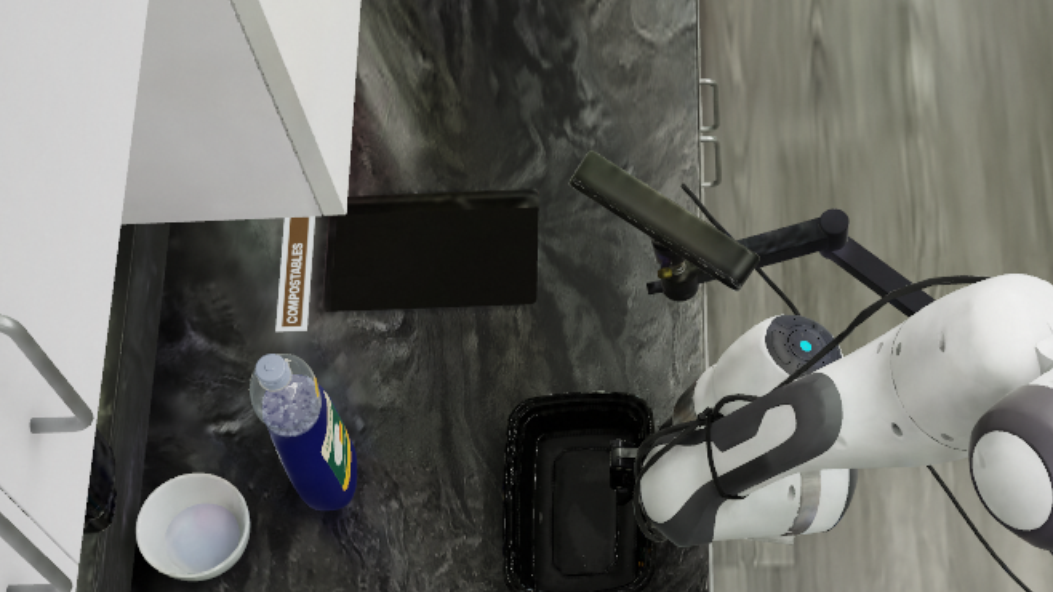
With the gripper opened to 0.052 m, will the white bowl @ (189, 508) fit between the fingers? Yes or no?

No

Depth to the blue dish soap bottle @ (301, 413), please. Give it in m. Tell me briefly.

Its depth is about 1.7 m.

